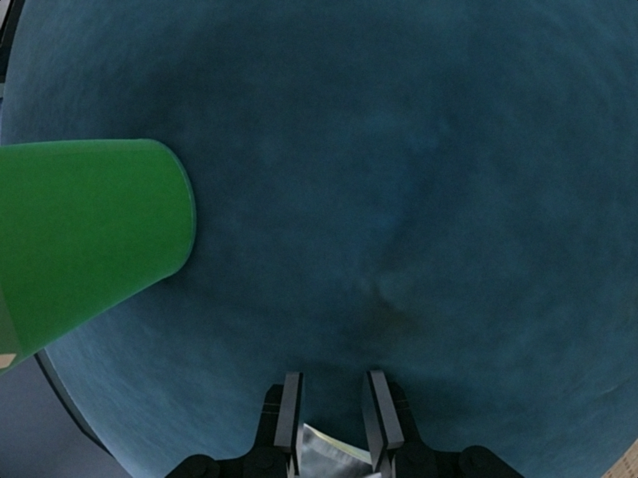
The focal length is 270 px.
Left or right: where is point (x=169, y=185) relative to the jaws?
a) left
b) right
a
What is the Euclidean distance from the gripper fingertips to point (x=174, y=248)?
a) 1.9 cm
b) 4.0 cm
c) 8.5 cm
c
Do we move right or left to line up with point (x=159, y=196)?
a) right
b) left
b
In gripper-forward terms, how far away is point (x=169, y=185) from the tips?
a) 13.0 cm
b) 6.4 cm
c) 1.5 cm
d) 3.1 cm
c
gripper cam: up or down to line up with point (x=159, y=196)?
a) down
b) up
b
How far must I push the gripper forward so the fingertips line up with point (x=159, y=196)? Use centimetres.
0.9 cm.
